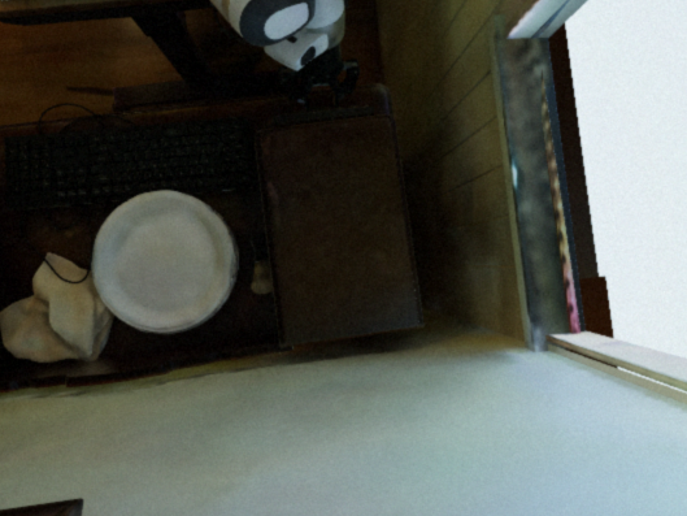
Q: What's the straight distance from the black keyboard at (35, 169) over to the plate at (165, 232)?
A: They're about 0.263 meters apart.
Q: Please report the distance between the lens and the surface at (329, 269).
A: Estimated at 0.907 meters.
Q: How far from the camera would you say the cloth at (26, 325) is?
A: The depth is 0.958 meters.
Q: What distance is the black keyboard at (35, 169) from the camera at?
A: 0.985 meters from the camera.
